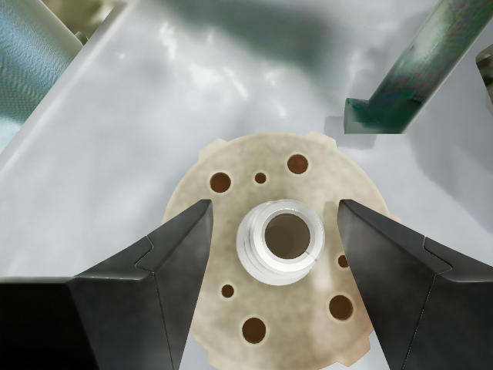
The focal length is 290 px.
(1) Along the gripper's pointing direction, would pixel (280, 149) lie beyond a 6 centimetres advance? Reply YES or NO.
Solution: NO
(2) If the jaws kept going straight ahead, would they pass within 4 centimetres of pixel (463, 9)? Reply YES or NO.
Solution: NO
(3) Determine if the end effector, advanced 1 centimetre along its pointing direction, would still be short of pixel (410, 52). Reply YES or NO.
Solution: YES
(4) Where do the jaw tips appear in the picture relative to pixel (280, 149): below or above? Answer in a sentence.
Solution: The jaw tips appear below pixel (280, 149) in the picture.
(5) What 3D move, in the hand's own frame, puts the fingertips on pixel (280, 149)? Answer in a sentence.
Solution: Move 0.3 centimetres to the right, 1.6 centimetres up and 2.7 centimetres forward.
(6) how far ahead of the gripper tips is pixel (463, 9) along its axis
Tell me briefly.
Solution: Around 1.4 centimetres to go.
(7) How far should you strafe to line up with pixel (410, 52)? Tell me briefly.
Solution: Around 5.1 centimetres to the right.
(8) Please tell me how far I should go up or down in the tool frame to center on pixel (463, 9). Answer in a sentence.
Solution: The up/down move of the end effector in its own frame that lines it up with pixel (463, 9) is 6.8 centimetres up.
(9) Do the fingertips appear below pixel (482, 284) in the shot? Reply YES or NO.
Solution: NO.
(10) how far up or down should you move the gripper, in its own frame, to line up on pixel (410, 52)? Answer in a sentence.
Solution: It's 5.6 centimetres up.
